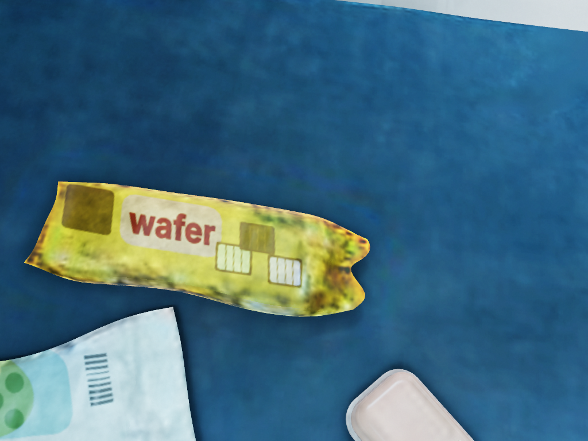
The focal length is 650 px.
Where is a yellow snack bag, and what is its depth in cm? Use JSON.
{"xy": [301, 270], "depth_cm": 38.6}
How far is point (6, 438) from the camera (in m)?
0.342
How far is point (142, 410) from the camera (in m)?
0.361
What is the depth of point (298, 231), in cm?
39.7
